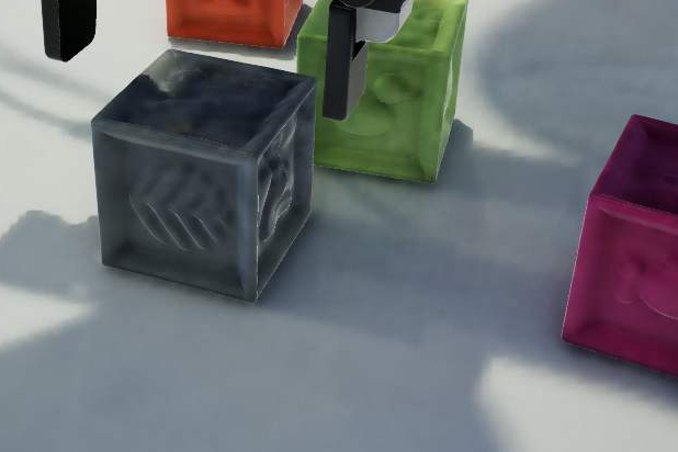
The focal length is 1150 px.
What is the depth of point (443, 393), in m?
0.329
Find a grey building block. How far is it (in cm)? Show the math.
Location: (227, 210)
Opposite edges: (178, 284), (221, 58)
Apparent size = sqrt((221 - 178)**2 + (284 - 58)**2) = 230 px
Real size ~ 7.5 cm
Depth = focal length * real size / apparent size = 1150 * 7.5 / 230 = 37.5 cm
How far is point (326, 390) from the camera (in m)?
0.328
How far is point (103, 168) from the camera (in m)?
0.352
